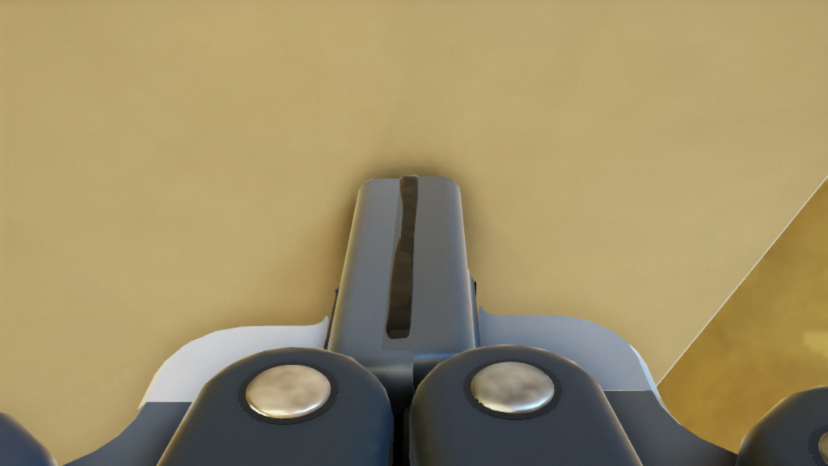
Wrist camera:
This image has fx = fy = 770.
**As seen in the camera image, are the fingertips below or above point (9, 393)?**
The fingertips appear above point (9, 393) in the camera image.

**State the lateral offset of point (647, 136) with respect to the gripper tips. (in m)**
Probably 0.028 metres right.

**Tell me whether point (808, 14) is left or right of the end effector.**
It's right for point (808, 14).

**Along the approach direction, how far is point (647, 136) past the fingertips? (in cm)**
0.6 centimetres ahead.

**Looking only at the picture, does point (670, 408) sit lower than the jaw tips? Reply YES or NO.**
YES.

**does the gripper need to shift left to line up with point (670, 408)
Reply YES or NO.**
NO

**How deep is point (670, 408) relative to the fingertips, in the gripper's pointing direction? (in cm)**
Looks like 15.8 centimetres.

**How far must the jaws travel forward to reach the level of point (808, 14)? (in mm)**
8 millimetres forward.

